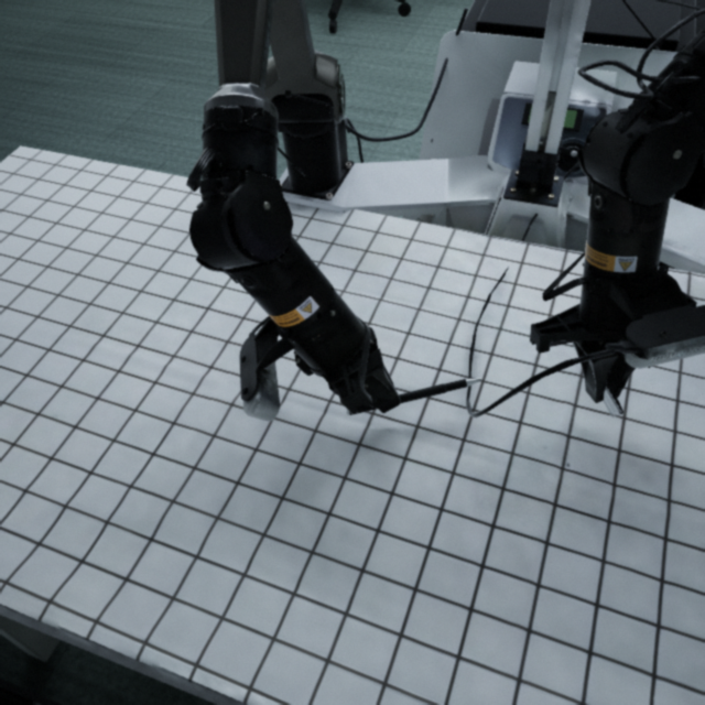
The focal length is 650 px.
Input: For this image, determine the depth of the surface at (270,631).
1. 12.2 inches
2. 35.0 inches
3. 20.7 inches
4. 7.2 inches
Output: 3
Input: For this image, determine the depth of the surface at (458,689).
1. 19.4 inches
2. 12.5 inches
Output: 1
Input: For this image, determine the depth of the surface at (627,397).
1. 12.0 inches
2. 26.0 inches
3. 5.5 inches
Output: 2
